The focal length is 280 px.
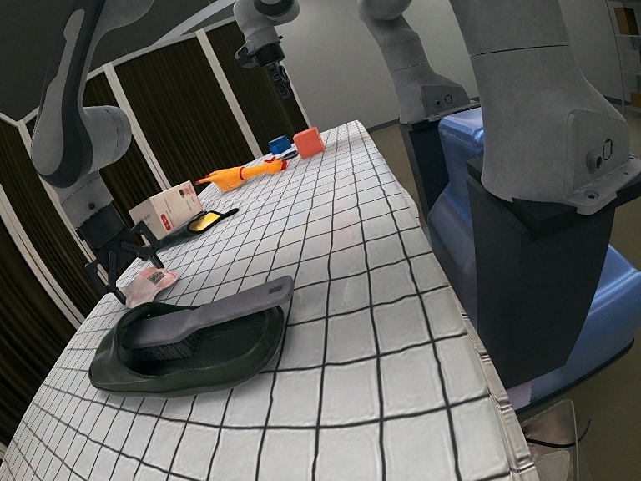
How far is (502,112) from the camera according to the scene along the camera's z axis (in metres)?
0.193

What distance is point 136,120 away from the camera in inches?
38.52

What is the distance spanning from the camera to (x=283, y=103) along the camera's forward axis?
4.541ft

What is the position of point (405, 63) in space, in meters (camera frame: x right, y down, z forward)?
(0.203, -0.425, 0.552)

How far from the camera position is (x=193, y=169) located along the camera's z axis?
1.222m

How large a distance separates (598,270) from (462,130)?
31.9cm

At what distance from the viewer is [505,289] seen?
27.6cm

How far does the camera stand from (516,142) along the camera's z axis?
19.6 cm

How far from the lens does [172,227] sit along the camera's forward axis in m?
0.617

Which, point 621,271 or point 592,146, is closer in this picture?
point 592,146

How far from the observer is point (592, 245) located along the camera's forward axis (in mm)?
200

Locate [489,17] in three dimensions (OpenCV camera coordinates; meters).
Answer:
(0.137, -0.181, 0.145)

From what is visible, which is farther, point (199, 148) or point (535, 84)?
point (199, 148)

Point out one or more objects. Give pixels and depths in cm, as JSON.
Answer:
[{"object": "coral red cube", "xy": [308, 148], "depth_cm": 75.6}, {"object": "orange rubber chicken", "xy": [221, 177], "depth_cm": 79.9}, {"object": "grey brush", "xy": [153, 344], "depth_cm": 20.7}]

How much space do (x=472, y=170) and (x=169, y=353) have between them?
0.396 m

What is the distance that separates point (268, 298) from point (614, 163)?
361mm

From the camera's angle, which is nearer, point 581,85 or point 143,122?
point 581,85

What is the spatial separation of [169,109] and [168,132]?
0.372 ft
